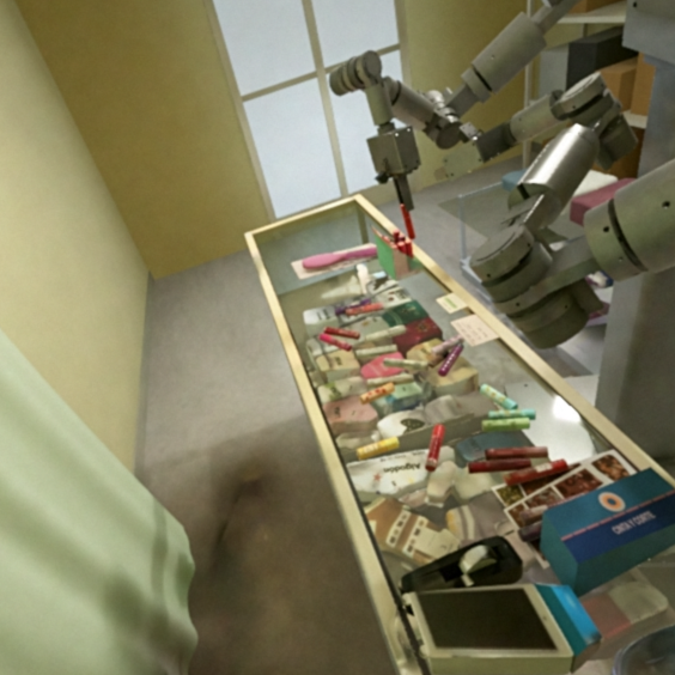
**What's the camera depth reading for the photo leaflets located at 615,472 in metres? Answer in JSON.**
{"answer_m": 0.684}

**What's the camera depth reading for the blue carton located at 646,524 in metres? Answer in JSON.**
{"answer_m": 0.548}

**What's the camera depth reading for the spot at pixel 668,183 in metres? Answer in JSON.**
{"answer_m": 0.503}

